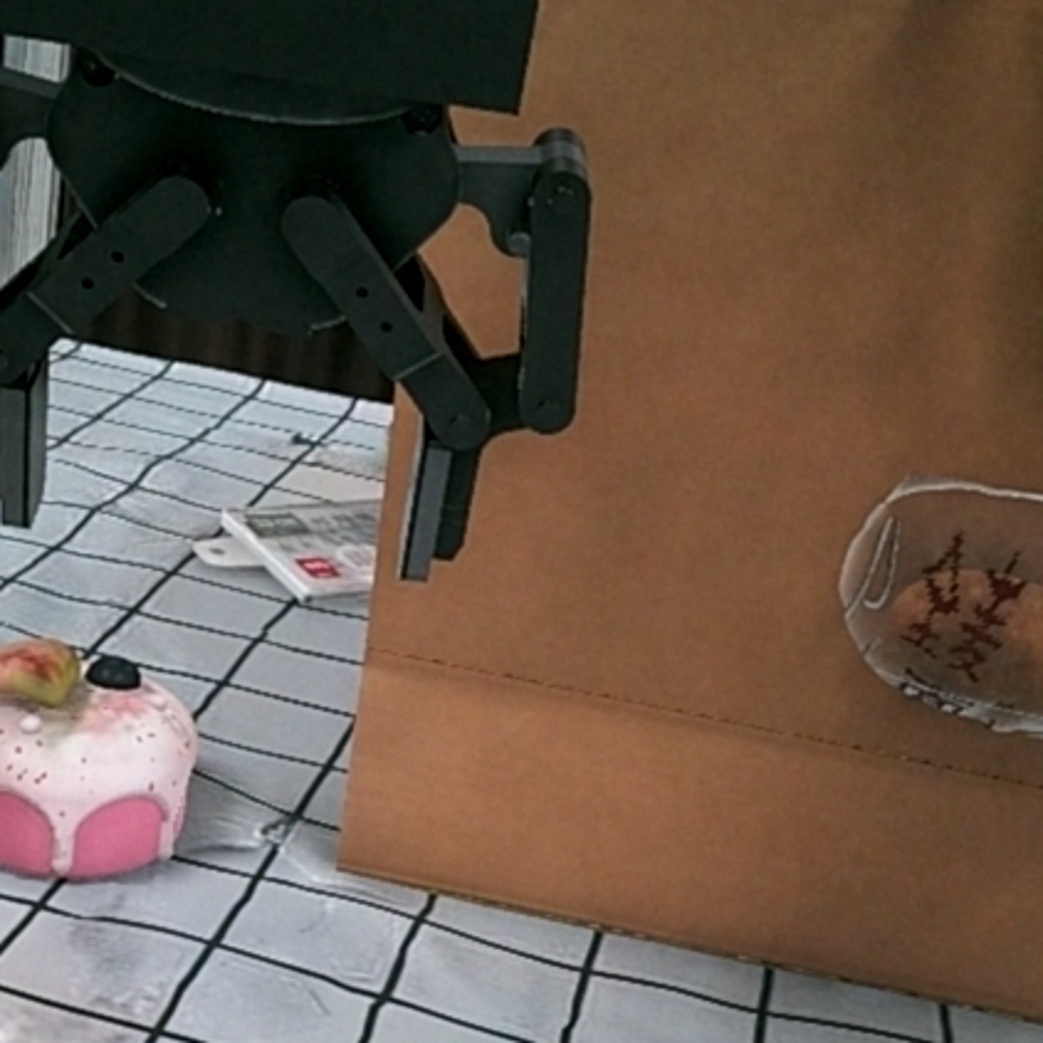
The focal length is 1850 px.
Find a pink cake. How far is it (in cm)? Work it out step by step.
Position in the image: (77, 767)
Edge pixels: (55, 637), (87, 877)
Size in pixels = √((87 - 55)² + (877 - 637)²) = 242 px
True size ≈ 6.5 cm
Depth = focal length × true size / size in pixels = 1850 × 6.5 / 242 = 49.7 cm
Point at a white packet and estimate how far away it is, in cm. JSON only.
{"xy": [334, 554], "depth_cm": 71.2}
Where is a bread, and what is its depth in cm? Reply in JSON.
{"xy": [1031, 577], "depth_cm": 43.8}
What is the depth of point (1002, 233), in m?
0.42
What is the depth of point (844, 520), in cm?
45.9
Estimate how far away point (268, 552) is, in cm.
70.4
